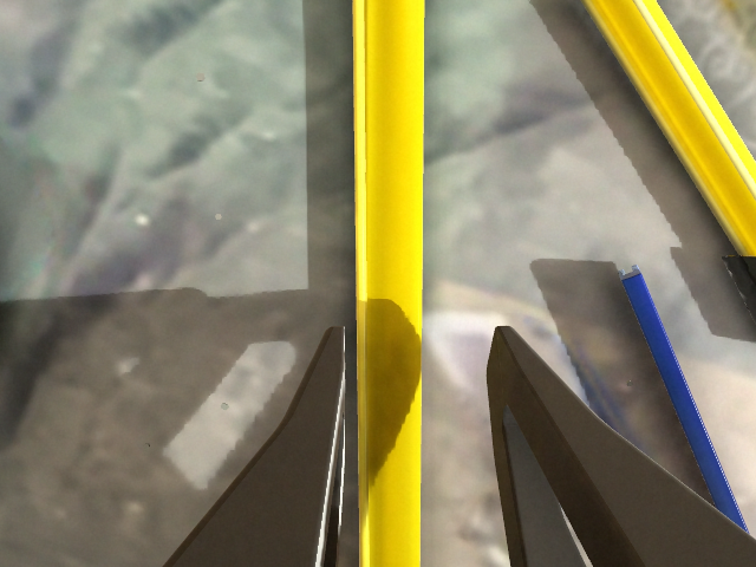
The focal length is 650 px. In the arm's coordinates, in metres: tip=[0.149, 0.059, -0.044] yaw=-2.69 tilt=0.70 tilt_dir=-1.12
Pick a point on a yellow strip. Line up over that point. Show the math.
Yellow strip: pixel (402, 82)
Going straight down, the gripper lands at: (411, 338)
Gap right in the image ~ -0.002 m
Gap up in the image ~ 0.054 m
Image right, in the arm's axes = (cos(yaw), sin(yaw)) = (cos(-2.69), sin(-2.69)) = (-0.900, -0.436)
Image up, in the arm's axes = (-sin(yaw), cos(yaw)) = (0.436, -0.900)
Move = gap right * image right + gap up * image up = -0.002 * (-0.900, -0.436) + 0.054 * (0.436, -0.900) = (0.025, -0.048) m
Goal = tip + move = (0.149, 0.059) + (0.025, -0.048) = (0.174, 0.011) m
Distance to move = sqrt(0.025**2 + (-0.048)**2) = 0.054 m
Lined up before moving (within 0.02 m)? 0.054 >= 0.02, so no
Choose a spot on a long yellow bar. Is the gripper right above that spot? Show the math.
Long yellow bar: pixel (660, 57)
Going straight down, the gripper lands at: (411, 338)
Gap right in the image ~ 0.052 m
Gap up in the image ~ 0.059 m
Image right, in the arm's axes = (cos(yaw), sin(yaw)) = (cos(-2.69), sin(-2.69)) = (-0.900, -0.436)
Image up, in the arm's axes = (-sin(yaw), cos(yaw)) = (0.436, -0.900)
Move = gap right * image right + gap up * image up = 0.052 * (-0.900, -0.436) + 0.059 * (0.436, -0.900) = (-0.021, -0.076) m
Goal = tip + move = (0.149, 0.059) + (-0.021, -0.076) = (0.128, -0.017) m
Distance to move = sqrt((-0.021)**2 + (-0.076)**2) = 0.079 m
Lined up (within 0.02 m)? 0.079 >= 0.02, so no
